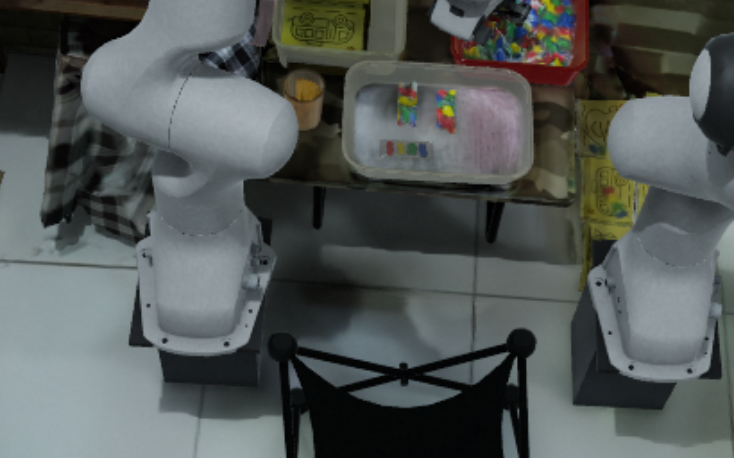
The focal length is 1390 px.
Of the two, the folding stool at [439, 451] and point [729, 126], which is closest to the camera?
Point [729, 126]
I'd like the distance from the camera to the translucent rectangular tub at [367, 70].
Approx. 2.05 m
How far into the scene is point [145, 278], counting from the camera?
Approx. 1.88 m
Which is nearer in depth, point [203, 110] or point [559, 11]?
Point [203, 110]
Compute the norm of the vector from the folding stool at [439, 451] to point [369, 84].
Approx. 0.57 m
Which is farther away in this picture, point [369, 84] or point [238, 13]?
Point [369, 84]
